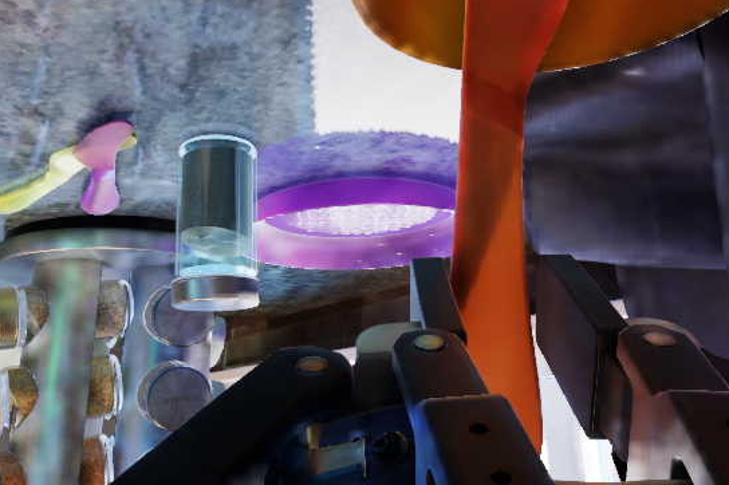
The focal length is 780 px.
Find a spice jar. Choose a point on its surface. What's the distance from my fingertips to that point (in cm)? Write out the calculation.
Where the fingertips would meet: at (489, 297), depth ≈ 16.8 cm
Spice jar: at (18, 327), depth ≈ 53.7 cm
Forward = object depth - fingertip depth = 53.7 - 16.8 = 36.9 cm
Right of the fingertips ≈ -26.6 cm
Down from the fingertips ≈ 8.5 cm
Distance = √(forward² + right² + down²) = √(36.9² + (-26.6)² + 8.5²) = 46.3 cm
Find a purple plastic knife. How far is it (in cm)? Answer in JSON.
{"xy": [94, 198], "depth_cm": 48.9}
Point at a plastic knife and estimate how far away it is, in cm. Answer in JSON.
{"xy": [70, 166], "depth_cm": 45.3}
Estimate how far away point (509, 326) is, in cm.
16.3
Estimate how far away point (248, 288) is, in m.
0.40
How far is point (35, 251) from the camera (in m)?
0.55
